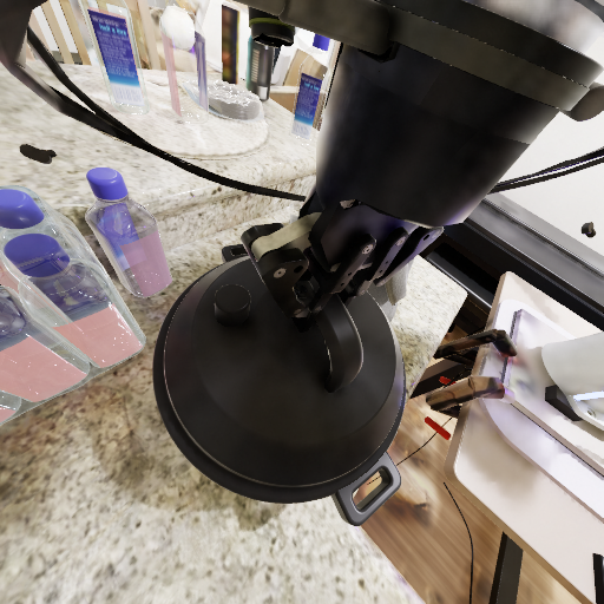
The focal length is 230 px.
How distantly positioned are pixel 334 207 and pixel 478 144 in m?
0.05

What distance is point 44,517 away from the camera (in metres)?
0.22

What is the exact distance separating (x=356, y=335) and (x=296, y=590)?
0.27 metres

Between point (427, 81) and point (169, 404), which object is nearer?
point (427, 81)

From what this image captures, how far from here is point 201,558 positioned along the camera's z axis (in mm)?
230

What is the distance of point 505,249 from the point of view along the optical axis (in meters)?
1.10

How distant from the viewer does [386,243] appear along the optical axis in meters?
0.13

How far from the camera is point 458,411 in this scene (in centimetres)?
44.2

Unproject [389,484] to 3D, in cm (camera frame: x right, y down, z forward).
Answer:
(7.9, 16.3, 20.9)

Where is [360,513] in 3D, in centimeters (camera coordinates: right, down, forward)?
(4.8, 17.3, 19.1)

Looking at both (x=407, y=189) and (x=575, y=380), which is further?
(x=575, y=380)

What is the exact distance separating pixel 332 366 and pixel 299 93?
57.3cm

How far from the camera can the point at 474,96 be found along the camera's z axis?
0.191ft

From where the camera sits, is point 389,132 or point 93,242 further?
point 93,242

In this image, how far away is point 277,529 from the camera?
0.840 ft

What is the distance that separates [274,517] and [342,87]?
36.4 cm

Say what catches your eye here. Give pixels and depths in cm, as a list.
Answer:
- clear plastic package (234, 103): 50.4 cm
- bottle (138, 243): 28.7 cm
- black domed lid (325, 438): 18.2 cm

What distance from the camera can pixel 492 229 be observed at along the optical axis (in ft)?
3.65
